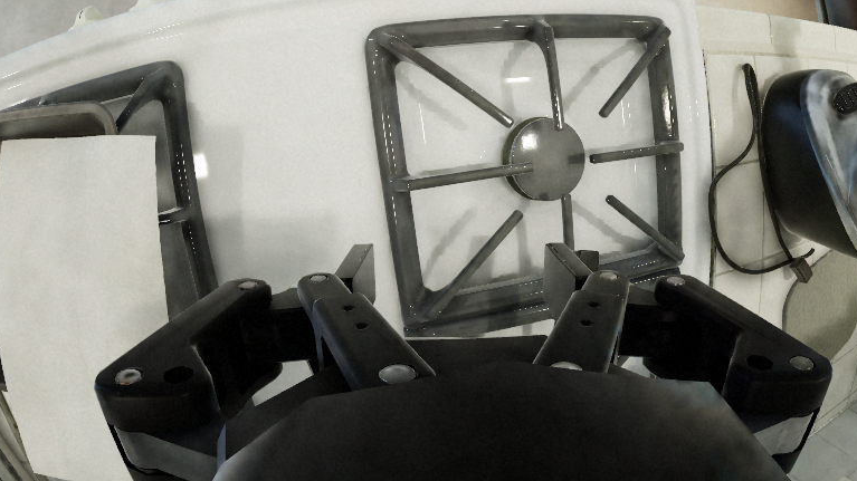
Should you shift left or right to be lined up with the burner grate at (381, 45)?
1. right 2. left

2.

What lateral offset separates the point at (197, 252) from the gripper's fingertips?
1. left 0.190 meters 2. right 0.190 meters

1.

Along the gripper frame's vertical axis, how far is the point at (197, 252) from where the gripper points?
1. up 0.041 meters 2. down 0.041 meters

2.

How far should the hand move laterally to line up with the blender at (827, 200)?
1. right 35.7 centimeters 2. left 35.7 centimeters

1.

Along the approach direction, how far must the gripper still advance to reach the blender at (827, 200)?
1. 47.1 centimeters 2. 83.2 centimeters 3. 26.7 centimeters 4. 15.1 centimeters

4.

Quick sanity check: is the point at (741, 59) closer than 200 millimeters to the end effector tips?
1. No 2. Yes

1.

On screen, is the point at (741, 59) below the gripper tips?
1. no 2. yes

1.

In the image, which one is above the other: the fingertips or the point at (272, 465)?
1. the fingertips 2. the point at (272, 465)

1.

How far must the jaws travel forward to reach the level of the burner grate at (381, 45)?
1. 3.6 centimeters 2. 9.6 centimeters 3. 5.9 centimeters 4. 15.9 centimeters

4.

